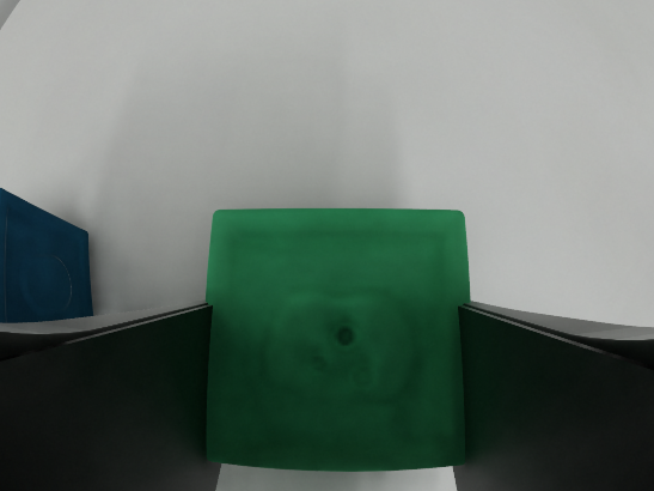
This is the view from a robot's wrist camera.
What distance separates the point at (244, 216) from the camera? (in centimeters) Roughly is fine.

7cm

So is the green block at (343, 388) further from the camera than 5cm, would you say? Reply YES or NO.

YES

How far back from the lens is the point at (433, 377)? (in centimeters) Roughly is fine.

7cm

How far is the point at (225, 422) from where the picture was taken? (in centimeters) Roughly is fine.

6cm

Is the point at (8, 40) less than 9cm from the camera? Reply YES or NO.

NO

